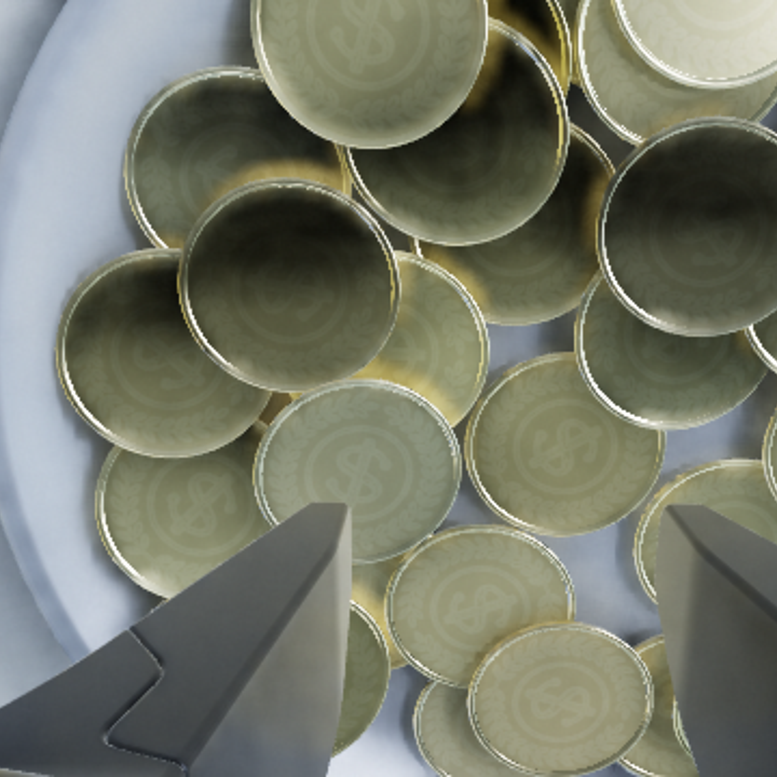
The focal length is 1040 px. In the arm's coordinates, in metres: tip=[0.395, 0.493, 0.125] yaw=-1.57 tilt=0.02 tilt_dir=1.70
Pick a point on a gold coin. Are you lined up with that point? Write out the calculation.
Gold coin: at (372, 469)
Going straight down, the gripper lands at: (487, 360)
Offset right in the image ~ -0.018 m
Offset up in the image ~ -0.018 m
Image right, in the arm's axes = (cos(yaw), sin(yaw)) = (cos(-1.57), sin(-1.57)) = (0.001, -1.000)
Image up, in the arm's axes = (-sin(yaw), cos(yaw)) = (1.000, 0.001)
Move = offset right * image right + offset up * image up = -0.018 * (0.001, -1.000) + (-0.018) * (1.000, 0.001) = (-0.018, 0.018) m
New position = tip + move = (0.395, 0.493) + (-0.018, 0.018) = (0.377, 0.511) m
Distance to move = sqrt((-0.018)**2 + 0.018**2) = 0.025 m
Lined up (within 0.02 m)? 0.025 >= 0.02, so no
